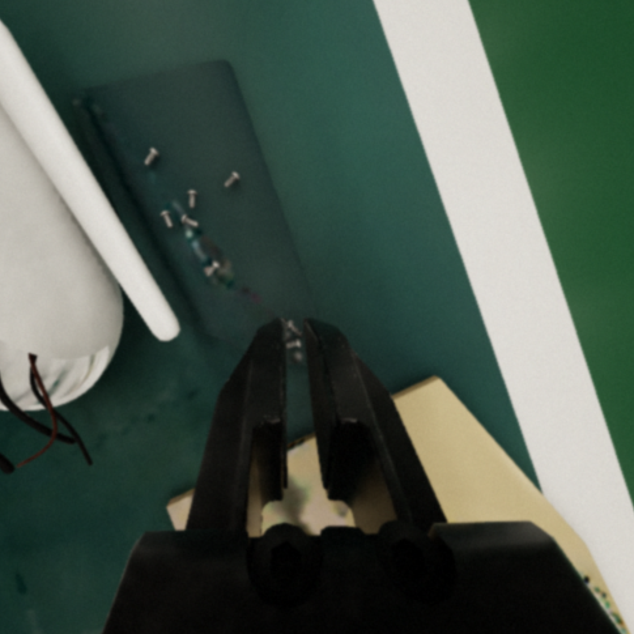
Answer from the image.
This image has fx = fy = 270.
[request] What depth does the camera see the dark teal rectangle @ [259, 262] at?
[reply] In camera coordinates, the dark teal rectangle has a depth of 125 millimeters.
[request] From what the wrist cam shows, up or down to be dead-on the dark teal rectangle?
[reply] For the jaws to point directly at the dark teal rectangle, the camera frame direction is up.
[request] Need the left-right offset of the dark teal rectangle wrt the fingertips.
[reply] The TCP must translate sideways to align with the dark teal rectangle, by 15 millimeters left.
